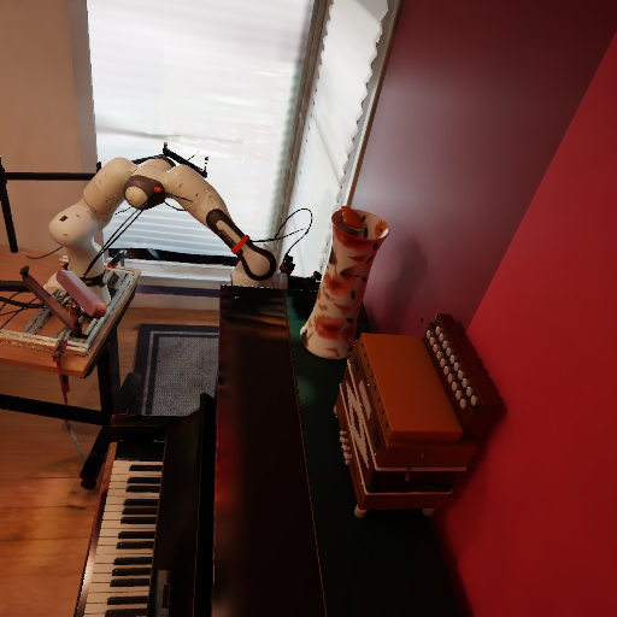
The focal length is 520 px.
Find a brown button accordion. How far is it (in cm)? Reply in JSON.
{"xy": [393, 450], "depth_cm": 82.1}
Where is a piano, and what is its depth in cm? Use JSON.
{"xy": [281, 548], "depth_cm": 86.7}
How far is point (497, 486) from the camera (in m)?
0.83
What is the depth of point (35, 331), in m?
1.79
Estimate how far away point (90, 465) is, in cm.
216.6
